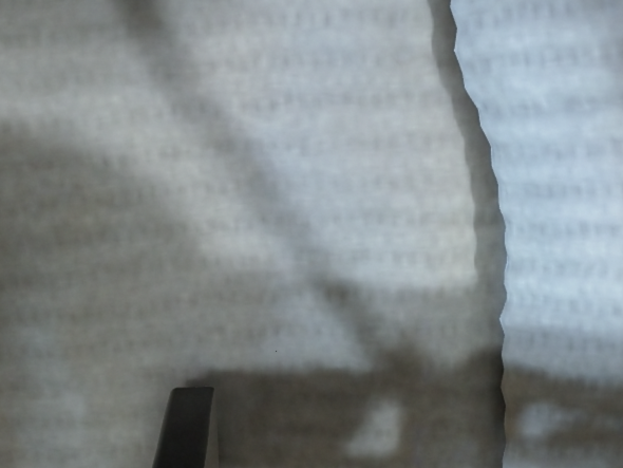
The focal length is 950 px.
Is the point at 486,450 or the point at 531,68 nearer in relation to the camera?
the point at 531,68

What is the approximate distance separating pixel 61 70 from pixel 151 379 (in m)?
0.053

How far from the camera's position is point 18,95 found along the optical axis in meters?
0.141

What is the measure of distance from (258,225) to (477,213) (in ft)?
0.115

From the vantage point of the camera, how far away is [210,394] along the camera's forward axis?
0.503ft

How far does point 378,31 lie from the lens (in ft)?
0.467

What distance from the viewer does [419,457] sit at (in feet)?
0.536

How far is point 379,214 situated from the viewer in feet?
0.496

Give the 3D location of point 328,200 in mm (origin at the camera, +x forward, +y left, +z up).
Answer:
(151, -3, 5)

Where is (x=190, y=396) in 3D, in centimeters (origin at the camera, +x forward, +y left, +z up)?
(15.2, 1.9, -2.6)

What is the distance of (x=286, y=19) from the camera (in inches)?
5.60

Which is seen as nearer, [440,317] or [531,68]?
[531,68]

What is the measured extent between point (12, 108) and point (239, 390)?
0.059 metres

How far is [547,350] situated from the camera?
0.147m

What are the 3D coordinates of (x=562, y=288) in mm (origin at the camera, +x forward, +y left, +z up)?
(142, -37, -8)

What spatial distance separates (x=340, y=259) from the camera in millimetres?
155

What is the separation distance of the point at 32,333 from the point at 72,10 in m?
0.052

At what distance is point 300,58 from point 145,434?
0.068 meters

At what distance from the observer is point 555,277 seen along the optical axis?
0.142 m
